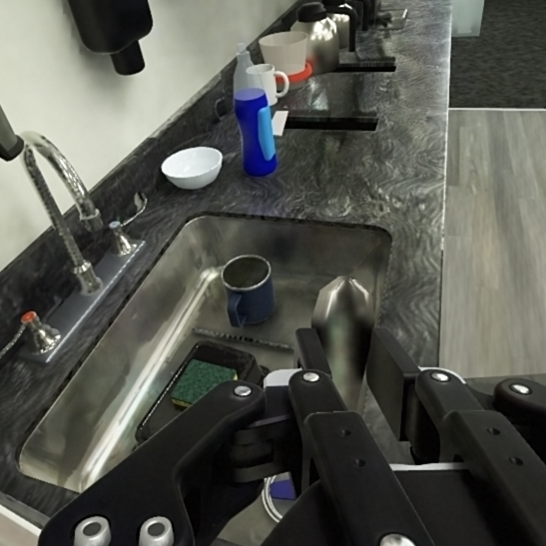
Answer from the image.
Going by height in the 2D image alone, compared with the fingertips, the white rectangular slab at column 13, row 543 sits lower.
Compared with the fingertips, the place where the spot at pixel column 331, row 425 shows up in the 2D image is lower.
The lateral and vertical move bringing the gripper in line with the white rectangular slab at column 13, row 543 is 16.6 cm to the left and 14.4 cm down.
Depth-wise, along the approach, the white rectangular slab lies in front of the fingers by 7.3 cm.
